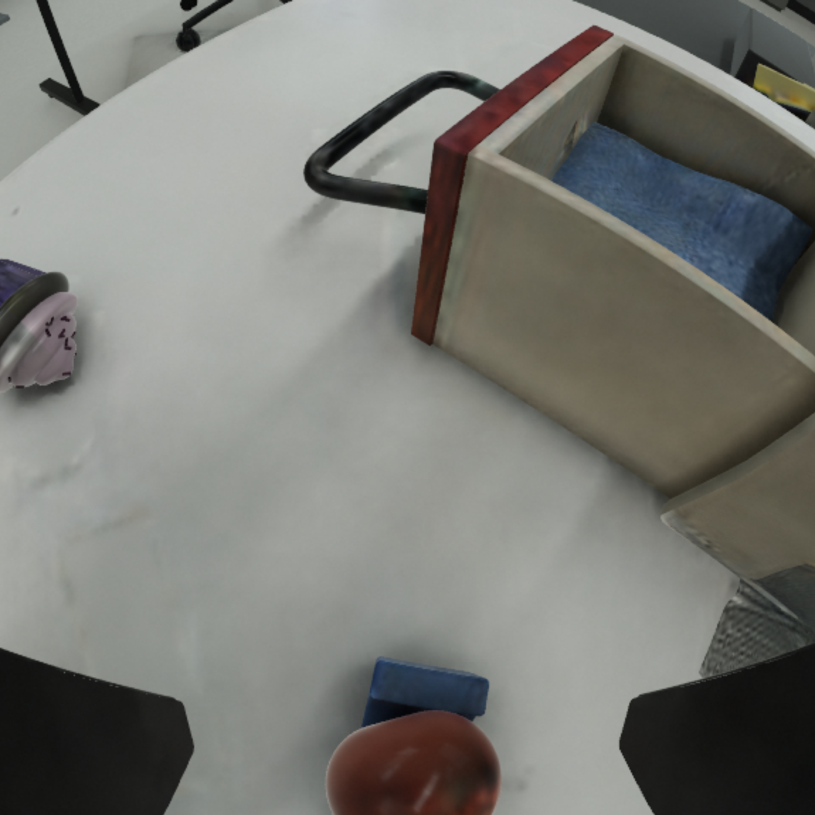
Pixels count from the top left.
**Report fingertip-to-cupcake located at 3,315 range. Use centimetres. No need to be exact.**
17 cm

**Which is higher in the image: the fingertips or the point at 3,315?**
the point at 3,315

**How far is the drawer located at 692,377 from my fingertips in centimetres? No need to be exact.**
11 cm

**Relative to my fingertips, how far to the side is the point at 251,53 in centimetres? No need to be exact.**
10 cm to the left

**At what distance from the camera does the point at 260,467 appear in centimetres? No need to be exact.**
17 cm

